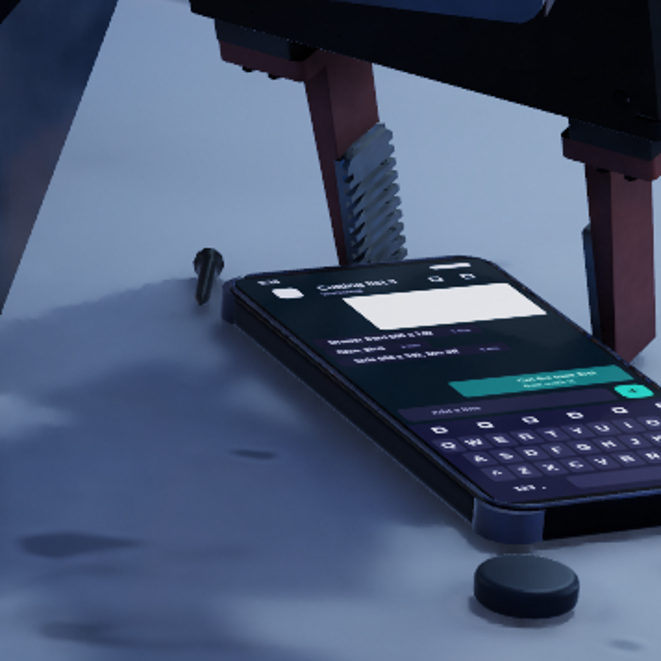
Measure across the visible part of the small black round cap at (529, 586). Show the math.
True size ≈ 2.3 cm
Edge pixels: (473, 586), (579, 586)
Apparent size = 579 − 473 = 106 px
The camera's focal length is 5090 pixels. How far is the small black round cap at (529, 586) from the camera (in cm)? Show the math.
Depth = focal length × true size / apparent size = 5090 × 2.3 / 106 = 110.4 cm
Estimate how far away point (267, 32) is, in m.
1.26
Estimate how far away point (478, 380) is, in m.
1.24
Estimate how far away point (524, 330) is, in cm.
127.2
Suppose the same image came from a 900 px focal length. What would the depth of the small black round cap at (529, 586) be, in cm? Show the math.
Depth = focal length × true size / apparent size = 900 × 2.3 / 106 = 19.5 cm
